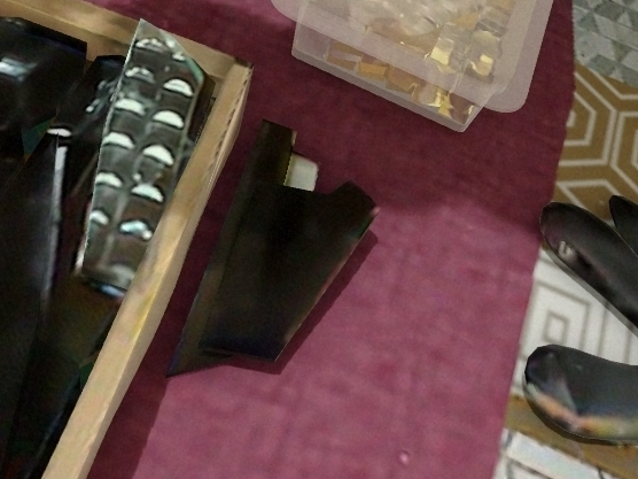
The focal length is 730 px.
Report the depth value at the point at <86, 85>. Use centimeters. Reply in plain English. The image puts the point at <86, 85> at a depth of 22.7 centimetres.
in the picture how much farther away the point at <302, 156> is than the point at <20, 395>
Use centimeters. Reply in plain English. The range offset of the point at <302, 156> beyond the point at <20, 395> is 9.5 centimetres.
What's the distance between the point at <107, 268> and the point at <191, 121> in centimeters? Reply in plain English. distance from the point at <107, 268> to the point at <191, 121> is roughly 5.5 centimetres
